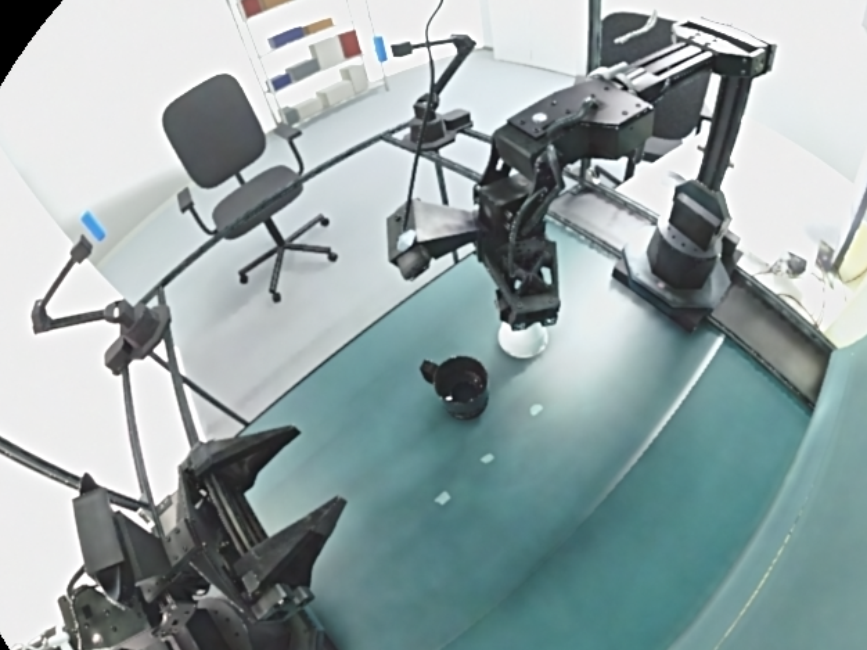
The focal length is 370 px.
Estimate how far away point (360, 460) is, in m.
0.53
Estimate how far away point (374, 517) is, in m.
0.48
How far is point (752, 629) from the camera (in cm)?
25.0
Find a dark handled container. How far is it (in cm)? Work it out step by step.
Position in the image: (475, 372)
Opposite edges: (452, 357), (459, 419)
Apparent span = √((459 - 452)² + (419 - 357)²) = 62 px
True span ≈ 9.2 cm
Depth = focal length · true span / apparent span = 370 · 9.2 / 62 = 54.9 cm
